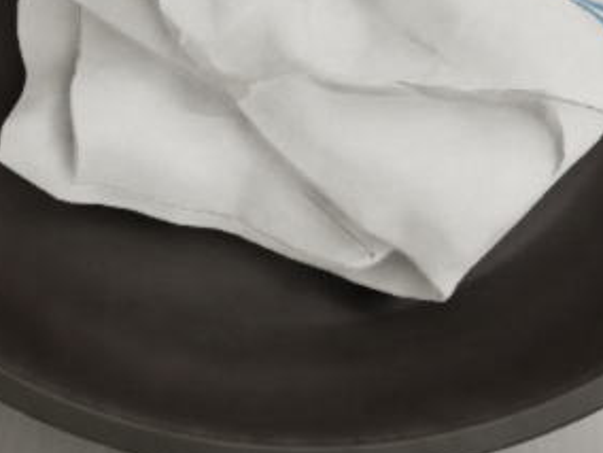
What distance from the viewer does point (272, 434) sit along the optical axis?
211 mm

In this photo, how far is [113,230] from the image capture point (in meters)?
0.267

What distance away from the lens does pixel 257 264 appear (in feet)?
0.876

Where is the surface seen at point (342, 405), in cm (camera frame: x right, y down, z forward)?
(1.1, 4.6, 23.7)

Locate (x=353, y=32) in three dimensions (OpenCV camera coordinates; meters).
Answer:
(0.013, -0.048, 0.223)

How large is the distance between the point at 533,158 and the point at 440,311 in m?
0.059

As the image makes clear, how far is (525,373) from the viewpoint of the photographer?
233 mm

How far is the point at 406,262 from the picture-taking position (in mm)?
247

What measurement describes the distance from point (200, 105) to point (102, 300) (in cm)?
6.3

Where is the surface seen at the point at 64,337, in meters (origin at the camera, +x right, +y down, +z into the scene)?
(-0.064, 0.030, 0.241)

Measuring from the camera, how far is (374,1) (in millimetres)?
221

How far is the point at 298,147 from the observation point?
236mm

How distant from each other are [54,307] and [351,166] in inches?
3.62

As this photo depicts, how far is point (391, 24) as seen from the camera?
0.221 meters

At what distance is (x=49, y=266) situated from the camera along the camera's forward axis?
10.24 inches

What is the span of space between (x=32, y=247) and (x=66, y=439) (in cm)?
5.6
